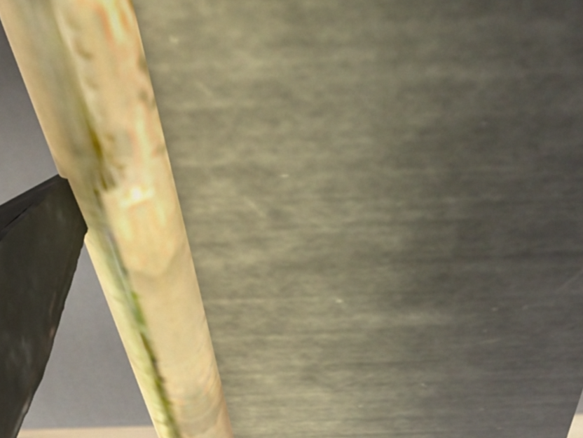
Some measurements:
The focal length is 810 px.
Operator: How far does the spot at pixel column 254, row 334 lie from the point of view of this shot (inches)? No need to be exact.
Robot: About 6 in
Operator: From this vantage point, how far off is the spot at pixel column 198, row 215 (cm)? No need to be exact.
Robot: About 14 cm
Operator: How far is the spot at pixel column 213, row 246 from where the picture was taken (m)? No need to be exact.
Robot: About 0.14 m
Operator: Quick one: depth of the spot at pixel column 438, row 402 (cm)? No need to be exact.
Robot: About 18 cm
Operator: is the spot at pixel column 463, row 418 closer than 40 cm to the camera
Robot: Yep
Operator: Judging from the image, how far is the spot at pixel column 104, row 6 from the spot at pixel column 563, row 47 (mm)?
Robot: About 60 mm
